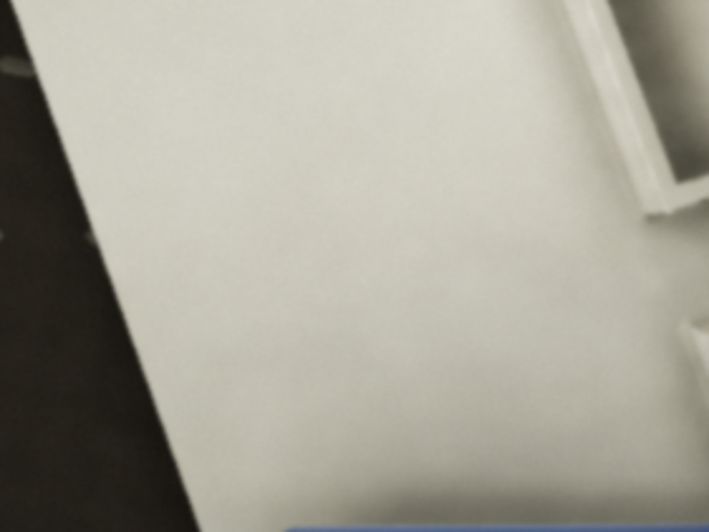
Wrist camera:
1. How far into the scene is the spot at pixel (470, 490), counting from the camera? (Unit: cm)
Maybe 11.4 cm.
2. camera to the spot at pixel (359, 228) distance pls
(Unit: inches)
4.5 in from the camera.
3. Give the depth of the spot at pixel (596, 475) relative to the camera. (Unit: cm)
The depth is 11.1 cm.
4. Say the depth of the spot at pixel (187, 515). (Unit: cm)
About 12.8 cm from the camera.
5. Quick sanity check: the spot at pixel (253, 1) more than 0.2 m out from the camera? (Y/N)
N
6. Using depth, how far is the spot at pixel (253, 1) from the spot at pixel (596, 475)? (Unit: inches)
The distance is about 2.7 in.
